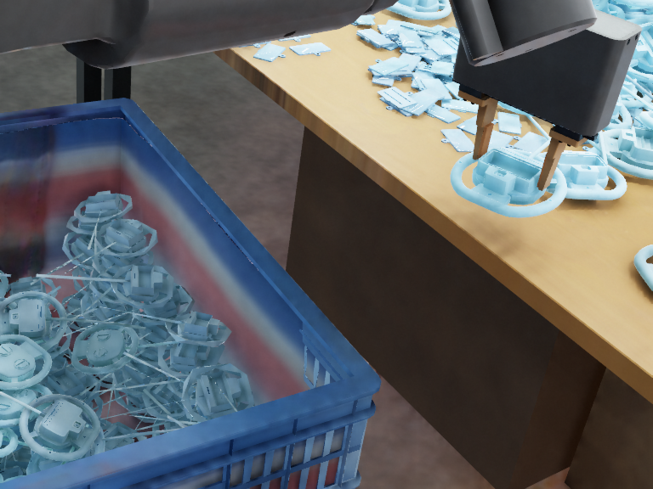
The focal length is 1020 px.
### Kindly provide the distance between the blue wheel housing near [502, 171] and pixel [631, 2].
(1) 0.47 m
(2) 0.24 m
(1)

### Which object lies further away from the lens, the blue wheel housing near [502, 171] or pixel [182, 361]?
(1) pixel [182, 361]
(2) the blue wheel housing near [502, 171]
(1)

### Tell me the distance from the camera to the blue plastic wheel near [52, 422].
(1) 2.73 m
(2) 1.32 m
(3) 5.66 m
(2)

### What distance is there between the blue plastic wheel near [52, 422] and pixel [280, 152]?
(1) 1.42 m
(2) 0.98 m
(1)

### Is pixel [488, 439] nearer to the point the photo was taken from than pixel [615, 272]?
(1) Yes
(2) No
(2)

